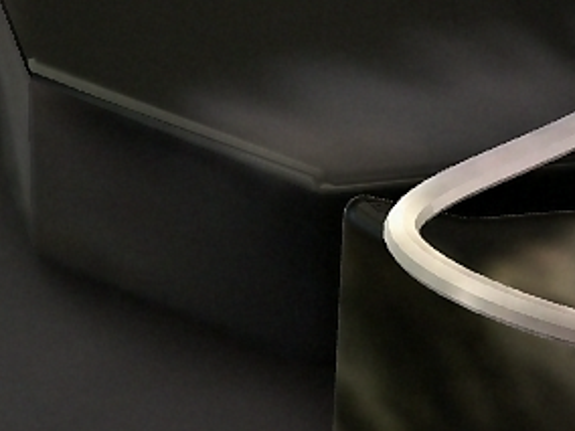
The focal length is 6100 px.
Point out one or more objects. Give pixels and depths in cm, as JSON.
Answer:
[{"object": "black block", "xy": [337, 19], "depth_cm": 57.5}]

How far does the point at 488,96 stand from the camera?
569 millimetres

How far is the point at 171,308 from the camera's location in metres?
0.585

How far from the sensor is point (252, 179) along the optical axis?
0.565 meters

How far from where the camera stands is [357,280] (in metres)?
0.556

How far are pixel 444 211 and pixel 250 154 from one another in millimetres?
19

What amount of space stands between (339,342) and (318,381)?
1.9 centimetres

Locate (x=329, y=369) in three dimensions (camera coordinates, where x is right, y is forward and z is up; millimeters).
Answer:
(4, 584, -15)

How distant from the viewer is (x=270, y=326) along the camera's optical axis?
579mm

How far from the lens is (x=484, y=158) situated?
21.43 inches

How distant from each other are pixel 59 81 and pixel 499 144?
4.2 centimetres

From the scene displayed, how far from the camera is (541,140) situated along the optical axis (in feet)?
1.792

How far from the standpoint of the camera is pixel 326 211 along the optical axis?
1.848 feet

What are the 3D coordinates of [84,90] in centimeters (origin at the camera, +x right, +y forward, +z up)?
(-1.9, 56.9, 1.2)
